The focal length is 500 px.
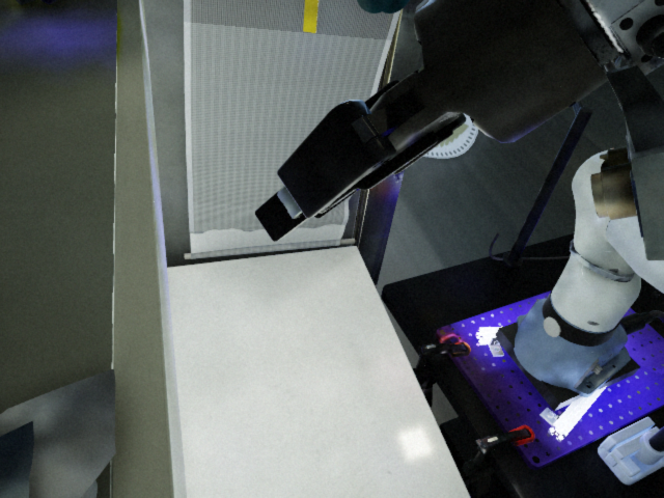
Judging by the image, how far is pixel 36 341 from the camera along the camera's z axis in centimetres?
19.2

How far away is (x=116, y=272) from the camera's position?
0.220 metres

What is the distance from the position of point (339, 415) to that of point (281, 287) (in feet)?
0.893

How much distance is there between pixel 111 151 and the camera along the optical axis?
11.22 inches

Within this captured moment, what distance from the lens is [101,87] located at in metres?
0.337

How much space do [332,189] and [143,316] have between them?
94 mm

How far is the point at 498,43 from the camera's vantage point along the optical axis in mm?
185

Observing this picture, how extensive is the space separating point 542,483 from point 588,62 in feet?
2.664

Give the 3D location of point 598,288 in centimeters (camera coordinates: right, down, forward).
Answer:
(40.3, 6.0, 75.5)

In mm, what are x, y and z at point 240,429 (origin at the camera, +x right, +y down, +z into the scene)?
(-134, 263, 730)

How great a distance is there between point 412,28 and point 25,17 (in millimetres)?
536

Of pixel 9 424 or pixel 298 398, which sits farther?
pixel 298 398

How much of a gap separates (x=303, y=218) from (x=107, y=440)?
0.148m

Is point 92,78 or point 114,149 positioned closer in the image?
point 114,149

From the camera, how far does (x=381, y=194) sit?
0.991 m

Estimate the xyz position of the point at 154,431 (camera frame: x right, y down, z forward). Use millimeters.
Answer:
(-61, 62, 171)

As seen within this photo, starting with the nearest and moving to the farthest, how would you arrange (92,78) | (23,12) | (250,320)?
(92,78) → (23,12) → (250,320)

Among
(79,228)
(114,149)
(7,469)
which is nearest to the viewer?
(7,469)

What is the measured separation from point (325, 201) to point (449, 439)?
1.521 meters

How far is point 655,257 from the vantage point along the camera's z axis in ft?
0.544

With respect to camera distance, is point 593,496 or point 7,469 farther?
point 593,496

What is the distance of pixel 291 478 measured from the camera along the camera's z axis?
27.00 inches

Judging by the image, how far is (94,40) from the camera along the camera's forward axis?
38.8 centimetres
